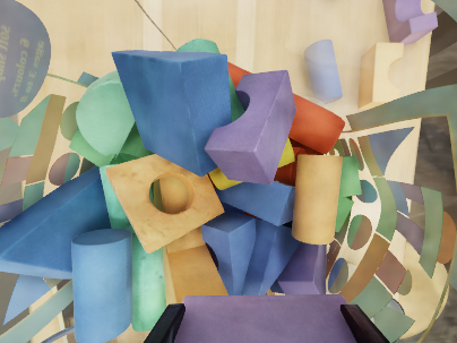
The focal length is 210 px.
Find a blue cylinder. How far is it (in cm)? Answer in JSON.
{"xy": [109, 315], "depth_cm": 15.7}
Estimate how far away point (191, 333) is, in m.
0.080
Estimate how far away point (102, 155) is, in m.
0.190
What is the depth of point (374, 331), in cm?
7.2
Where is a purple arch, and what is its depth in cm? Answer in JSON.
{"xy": [249, 140], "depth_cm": 12.8}
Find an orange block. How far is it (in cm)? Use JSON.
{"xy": [141, 212], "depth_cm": 16.8}
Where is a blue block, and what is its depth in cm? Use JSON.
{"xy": [181, 108], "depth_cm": 12.8}
